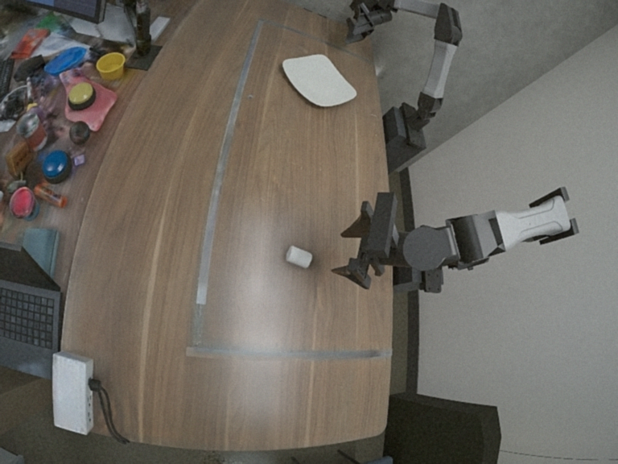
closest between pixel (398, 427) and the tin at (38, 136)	The tin at (38, 136)
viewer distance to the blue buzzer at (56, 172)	17.2in
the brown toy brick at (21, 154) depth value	15.2in
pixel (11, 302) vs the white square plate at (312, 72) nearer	Pixel (11, 302)
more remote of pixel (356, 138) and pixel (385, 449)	Pixel (385, 449)
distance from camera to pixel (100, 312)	16.1in
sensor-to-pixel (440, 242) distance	12.9in
